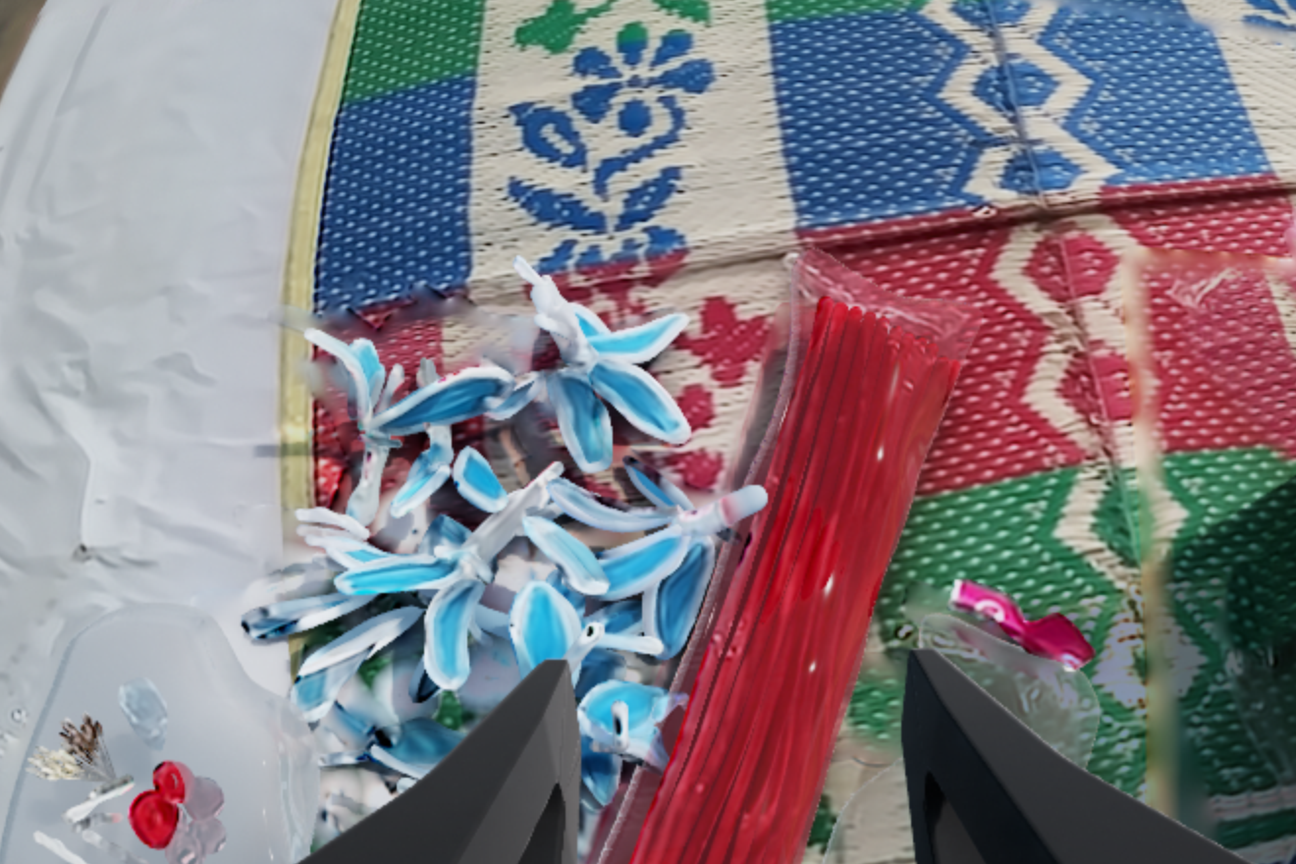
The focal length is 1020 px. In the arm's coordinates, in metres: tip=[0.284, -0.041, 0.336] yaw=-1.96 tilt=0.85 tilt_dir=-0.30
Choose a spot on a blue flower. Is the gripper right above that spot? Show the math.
Blue flower: pixel (456, 590)
Going straight down, the gripper lands at: (817, 772)
Offset right in the picture ≈ -0.166 m
Offset up in the picture ≈ 0.088 m
Picture right, in the arm's axes = (cos(yaw), sin(yaw)) = (cos(-1.96), sin(-1.96)) = (-0.379, -0.925)
Picture up, in the arm's axes = (-sin(yaw), cos(yaw)) = (0.925, -0.379)
Move = offset right · picture right + offset up · picture up = -0.166 · (-0.379, -0.925) + 0.088 · (0.925, -0.379) = (0.144, 0.120) m
New position = tip + move = (0.284, -0.041) + (0.144, 0.120) = (0.428, 0.079) m
Distance to move = √(0.144² + 0.120²) = 0.187 m
Lined up (within 0.02 m)? 0.187 ≥ 0.02, so no
